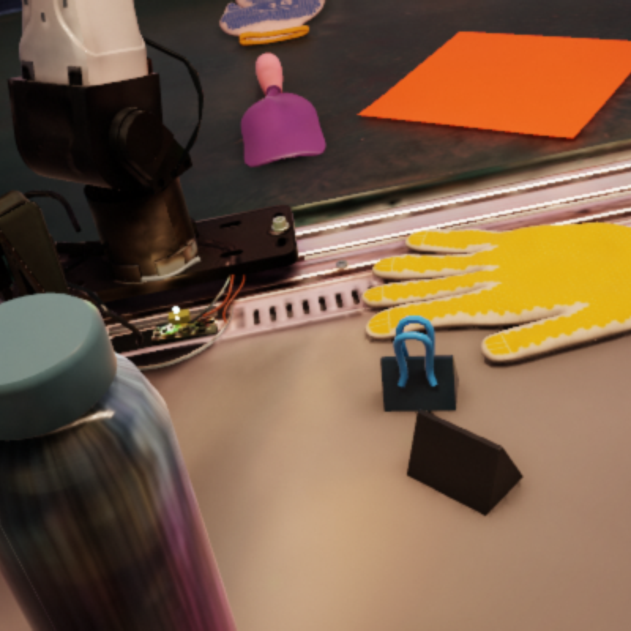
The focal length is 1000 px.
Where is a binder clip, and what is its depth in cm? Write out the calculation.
Location: (439, 380)
Edge pixels: (380, 363), (455, 363)
Apparent size = 455 - 380 = 75 px
Physical size ≈ 4.1 cm
Distance = focal length × physical size / apparent size = 1000 × 4.1 / 75 = 54.7 cm
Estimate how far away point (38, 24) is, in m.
0.587
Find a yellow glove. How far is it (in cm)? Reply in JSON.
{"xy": [497, 286], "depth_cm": 61.7}
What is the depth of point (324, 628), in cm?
44.6
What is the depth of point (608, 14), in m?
0.979
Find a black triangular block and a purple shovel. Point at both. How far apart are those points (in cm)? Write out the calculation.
Black triangular block: at (478, 458), depth ≈ 48.0 cm
Purple shovel: at (272, 122), depth ≈ 85.8 cm
Offset across the image ≈ 26.1 cm
Depth offset = 85.8 - 48.0 = 37.8 cm
Straight-line distance = √(offset across the image² + depth offset²) = √(26.1² + 37.8²) = 45.9 cm
